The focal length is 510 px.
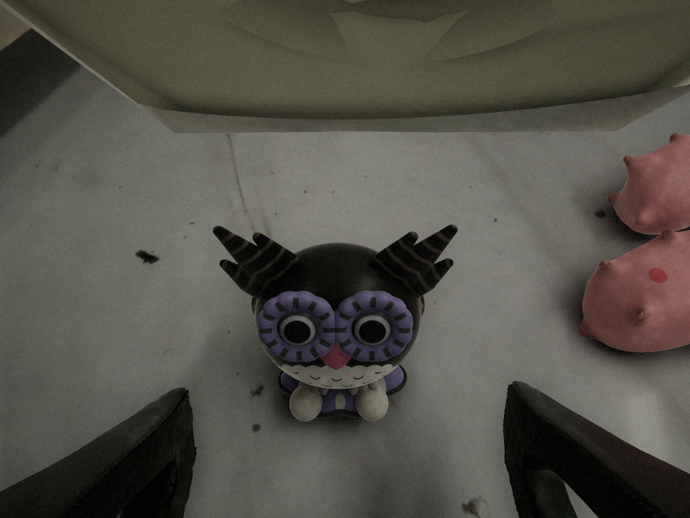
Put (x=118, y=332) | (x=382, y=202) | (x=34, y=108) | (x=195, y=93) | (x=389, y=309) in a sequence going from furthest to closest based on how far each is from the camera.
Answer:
1. (x=34, y=108)
2. (x=382, y=202)
3. (x=118, y=332)
4. (x=389, y=309)
5. (x=195, y=93)

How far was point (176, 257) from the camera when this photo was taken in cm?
17.0

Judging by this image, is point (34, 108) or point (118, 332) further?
point (34, 108)

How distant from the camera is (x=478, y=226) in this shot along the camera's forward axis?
0.180 metres

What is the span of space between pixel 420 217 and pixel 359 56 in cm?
16.6

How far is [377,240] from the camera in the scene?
0.175 m

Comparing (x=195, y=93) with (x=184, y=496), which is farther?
(x=184, y=496)

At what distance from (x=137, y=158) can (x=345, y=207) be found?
87 millimetres

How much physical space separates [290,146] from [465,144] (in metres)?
0.072

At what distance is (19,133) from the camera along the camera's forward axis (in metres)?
0.211

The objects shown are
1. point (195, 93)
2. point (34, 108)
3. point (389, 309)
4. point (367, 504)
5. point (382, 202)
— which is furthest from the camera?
point (34, 108)

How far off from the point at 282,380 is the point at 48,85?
191mm

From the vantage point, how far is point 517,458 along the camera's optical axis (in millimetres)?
96

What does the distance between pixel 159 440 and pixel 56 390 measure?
0.071 m

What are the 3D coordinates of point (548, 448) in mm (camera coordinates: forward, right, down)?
(83, 33, 31)

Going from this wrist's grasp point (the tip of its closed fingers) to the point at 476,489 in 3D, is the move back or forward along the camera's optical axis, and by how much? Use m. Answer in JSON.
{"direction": "forward", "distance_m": 0.018}

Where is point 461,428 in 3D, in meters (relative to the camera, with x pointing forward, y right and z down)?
(0.133, 0.031, 0.044)

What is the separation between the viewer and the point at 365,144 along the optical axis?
209 mm

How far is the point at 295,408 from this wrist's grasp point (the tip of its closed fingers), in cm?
2.0

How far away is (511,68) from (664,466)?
0.224 feet

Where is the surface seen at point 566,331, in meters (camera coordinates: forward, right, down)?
(0.153, 0.066, 0.022)

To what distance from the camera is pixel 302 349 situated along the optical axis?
10.1 centimetres

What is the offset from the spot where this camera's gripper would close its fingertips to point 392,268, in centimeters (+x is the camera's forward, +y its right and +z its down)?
(0.1, 0.9, -3.0)

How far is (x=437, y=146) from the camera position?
0.209 meters

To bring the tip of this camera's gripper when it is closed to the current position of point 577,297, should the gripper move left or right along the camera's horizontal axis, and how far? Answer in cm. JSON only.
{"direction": "right", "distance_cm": 7.3}

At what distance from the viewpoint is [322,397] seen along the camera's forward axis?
0.412ft

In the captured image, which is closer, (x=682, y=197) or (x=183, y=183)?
(x=682, y=197)
